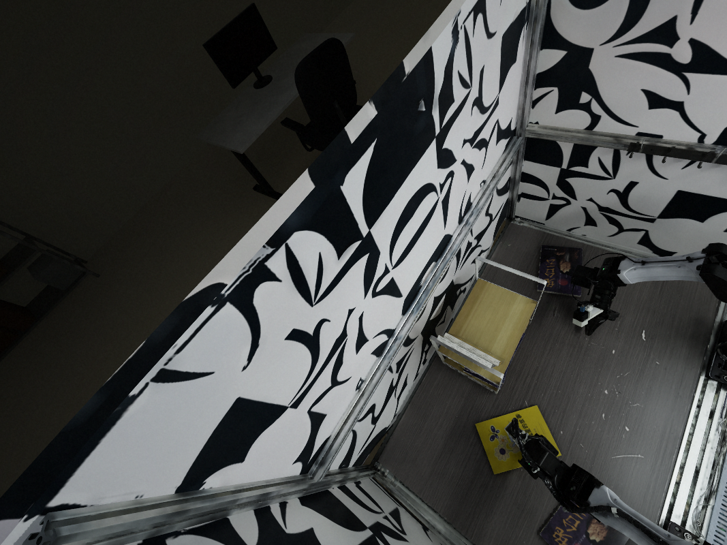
- In this picture, how far from the camera is pixel <624, 138>? Round it. Answer in a sentence.
- That's 0.83 m.
- Distance from camera: which is greater, the wooden shelf near <489, 320> or pixel <169, 523>? Tell me briefly.
- Farther: the wooden shelf near <489, 320>
- Which has more distance from the camera: pixel <272, 485> or pixel <584, 397>? Answer in a sentence.
- Pixel <584, 397> lies farther out.
